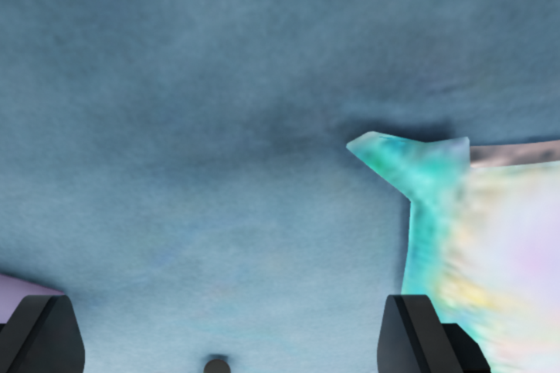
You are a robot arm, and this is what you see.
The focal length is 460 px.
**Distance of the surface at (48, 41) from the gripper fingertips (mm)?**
approx. 78 mm

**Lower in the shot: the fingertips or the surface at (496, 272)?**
the fingertips

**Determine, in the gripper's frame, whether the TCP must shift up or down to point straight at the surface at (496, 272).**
down

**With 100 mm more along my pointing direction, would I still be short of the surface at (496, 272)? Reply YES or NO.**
NO

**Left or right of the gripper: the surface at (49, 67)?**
left

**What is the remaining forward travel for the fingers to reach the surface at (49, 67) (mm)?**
approx. 46 mm

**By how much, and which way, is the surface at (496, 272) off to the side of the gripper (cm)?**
right: 7.7 cm

